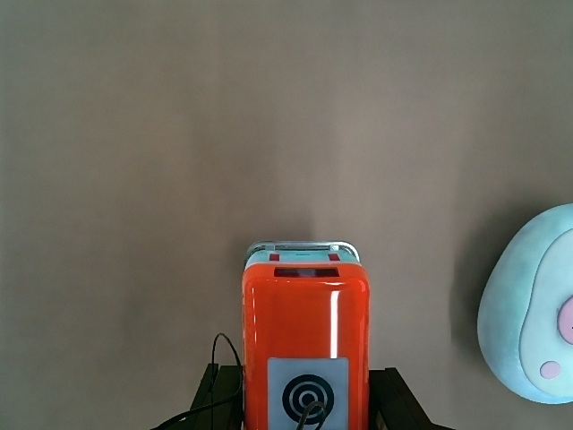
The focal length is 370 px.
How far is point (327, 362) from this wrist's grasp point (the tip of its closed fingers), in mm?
54

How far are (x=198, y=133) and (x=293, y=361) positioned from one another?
0.505 ft

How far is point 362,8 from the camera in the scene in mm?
226

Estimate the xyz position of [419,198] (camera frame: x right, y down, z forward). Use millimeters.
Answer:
(83, -10, 232)

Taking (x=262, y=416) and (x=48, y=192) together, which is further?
(x=48, y=192)

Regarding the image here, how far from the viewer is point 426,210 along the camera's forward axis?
0.764 ft

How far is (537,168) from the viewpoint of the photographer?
23.2 centimetres

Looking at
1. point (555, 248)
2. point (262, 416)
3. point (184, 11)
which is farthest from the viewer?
point (184, 11)

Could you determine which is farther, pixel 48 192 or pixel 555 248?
pixel 48 192

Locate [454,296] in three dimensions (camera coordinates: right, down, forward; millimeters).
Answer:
(106, 51, 236)

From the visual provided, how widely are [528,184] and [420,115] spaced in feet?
0.264

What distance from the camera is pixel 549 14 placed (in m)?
0.227

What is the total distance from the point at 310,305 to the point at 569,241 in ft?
0.451

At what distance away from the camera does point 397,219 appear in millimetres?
233

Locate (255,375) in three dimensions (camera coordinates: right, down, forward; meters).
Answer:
(-0.011, 0.055, 0.128)

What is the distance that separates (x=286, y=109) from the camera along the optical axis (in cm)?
22.9

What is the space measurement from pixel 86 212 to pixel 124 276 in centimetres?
4.6

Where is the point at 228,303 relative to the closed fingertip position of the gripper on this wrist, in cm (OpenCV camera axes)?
(-4.4, -2.1, 6.3)

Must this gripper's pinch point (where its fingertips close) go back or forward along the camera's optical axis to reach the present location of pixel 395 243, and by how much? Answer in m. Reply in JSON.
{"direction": "forward", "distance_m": 0.062}

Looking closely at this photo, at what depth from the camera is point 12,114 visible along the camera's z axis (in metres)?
0.228

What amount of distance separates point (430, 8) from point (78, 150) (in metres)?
0.232

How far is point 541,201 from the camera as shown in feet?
0.765

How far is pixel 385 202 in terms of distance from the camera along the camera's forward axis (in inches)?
9.15

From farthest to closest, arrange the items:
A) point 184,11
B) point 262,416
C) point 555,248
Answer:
1. point 184,11
2. point 555,248
3. point 262,416

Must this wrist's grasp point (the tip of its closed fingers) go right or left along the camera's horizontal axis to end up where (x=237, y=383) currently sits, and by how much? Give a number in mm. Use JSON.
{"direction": "left", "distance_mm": 27}

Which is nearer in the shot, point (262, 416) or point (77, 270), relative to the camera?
point (262, 416)

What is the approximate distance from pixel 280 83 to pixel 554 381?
8.37 inches
